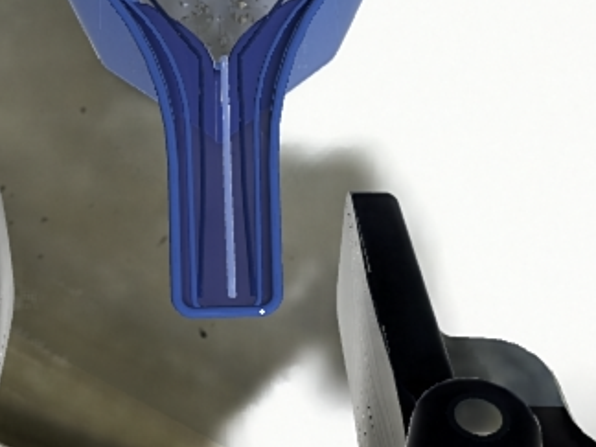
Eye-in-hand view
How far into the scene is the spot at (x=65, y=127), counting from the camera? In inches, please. About 8.2 in
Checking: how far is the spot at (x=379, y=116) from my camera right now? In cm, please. About 21.5 cm
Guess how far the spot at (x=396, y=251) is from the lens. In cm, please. About 12.2 cm
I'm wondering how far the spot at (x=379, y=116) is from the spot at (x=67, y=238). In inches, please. About 2.8 in
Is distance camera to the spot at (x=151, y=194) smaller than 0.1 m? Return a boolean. False
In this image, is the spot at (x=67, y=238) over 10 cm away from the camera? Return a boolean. True
